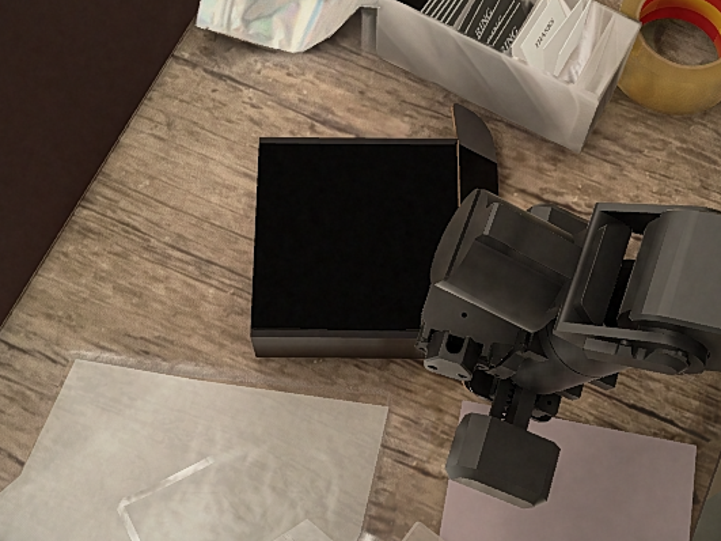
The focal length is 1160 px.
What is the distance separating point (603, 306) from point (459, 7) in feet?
1.320

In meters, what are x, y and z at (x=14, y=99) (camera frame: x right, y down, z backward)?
(-0.249, -0.122, -0.834)

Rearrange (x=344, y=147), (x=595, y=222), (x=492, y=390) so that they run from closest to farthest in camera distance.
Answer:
1. (x=595, y=222)
2. (x=492, y=390)
3. (x=344, y=147)

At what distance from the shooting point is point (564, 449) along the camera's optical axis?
85.7 cm

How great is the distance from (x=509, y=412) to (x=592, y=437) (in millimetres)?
175

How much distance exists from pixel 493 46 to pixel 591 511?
1.159ft

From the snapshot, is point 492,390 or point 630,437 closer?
point 492,390

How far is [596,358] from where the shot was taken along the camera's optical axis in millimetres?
577

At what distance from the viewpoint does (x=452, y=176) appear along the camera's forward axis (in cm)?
88.5

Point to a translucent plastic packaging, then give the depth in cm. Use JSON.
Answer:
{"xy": [45, 515], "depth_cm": 81.8}

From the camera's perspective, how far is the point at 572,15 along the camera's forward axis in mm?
888

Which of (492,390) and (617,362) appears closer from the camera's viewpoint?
(617,362)

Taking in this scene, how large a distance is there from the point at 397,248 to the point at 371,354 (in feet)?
0.272

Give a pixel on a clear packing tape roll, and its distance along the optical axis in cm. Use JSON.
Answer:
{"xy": [655, 82], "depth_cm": 92.8}

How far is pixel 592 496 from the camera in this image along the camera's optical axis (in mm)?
844

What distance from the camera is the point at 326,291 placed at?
0.850 metres

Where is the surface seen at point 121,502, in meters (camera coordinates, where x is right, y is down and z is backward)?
(-0.169, 0.164, -0.823)

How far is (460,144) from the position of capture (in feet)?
2.953

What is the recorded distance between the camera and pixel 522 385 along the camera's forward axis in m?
0.706
